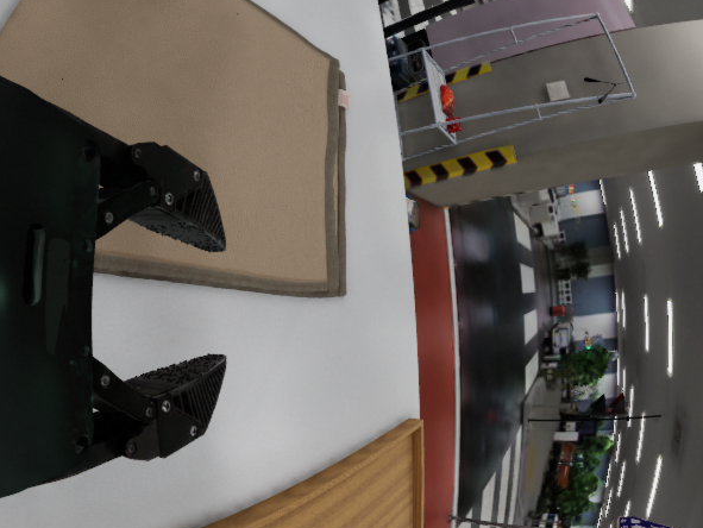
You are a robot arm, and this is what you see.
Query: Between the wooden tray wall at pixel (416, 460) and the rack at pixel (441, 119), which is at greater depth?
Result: rack
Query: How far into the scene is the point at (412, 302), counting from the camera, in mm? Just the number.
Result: 564
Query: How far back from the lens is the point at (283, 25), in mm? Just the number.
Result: 377
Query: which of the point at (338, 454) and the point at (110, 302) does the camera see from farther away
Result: point at (338, 454)
